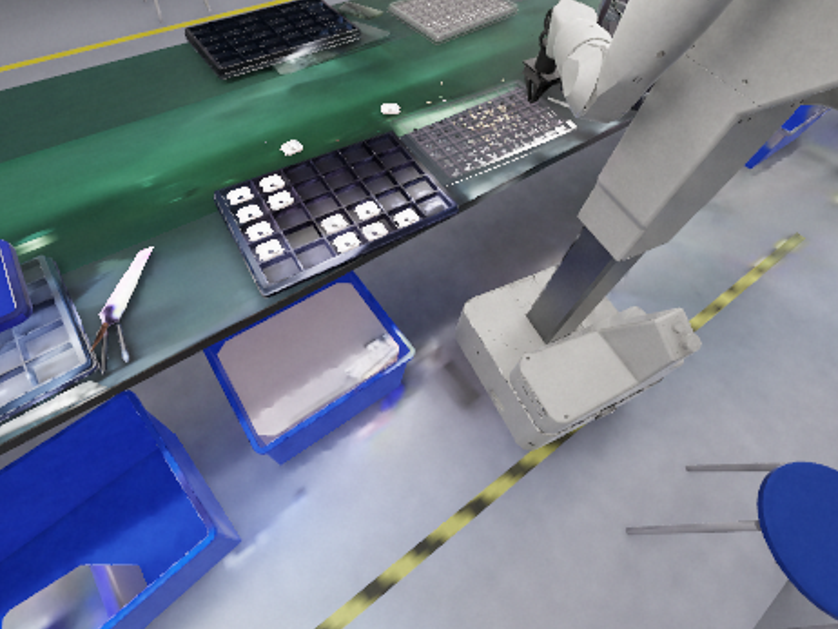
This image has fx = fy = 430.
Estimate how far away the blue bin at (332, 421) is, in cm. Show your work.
Actual size ≈ 51.9 cm
Edge pixels: (234, 411), (395, 325)
Size in the image = √((395 - 234)² + (411 - 325)²) = 183 px
Depth = focal length · actual size / size in the image = 430 · 51.9 / 183 = 122.0 cm
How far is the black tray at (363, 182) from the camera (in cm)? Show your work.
Actual size ≈ 47.1 cm
Edge pixels: (238, 244), (422, 164)
Size in the image = √((422 - 238)² + (244 - 164)²) = 201 px
Depth = focal length · actual size / size in the image = 430 · 47.1 / 201 = 100.8 cm
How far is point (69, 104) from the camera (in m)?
1.134
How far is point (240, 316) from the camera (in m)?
0.823
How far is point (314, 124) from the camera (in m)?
1.152
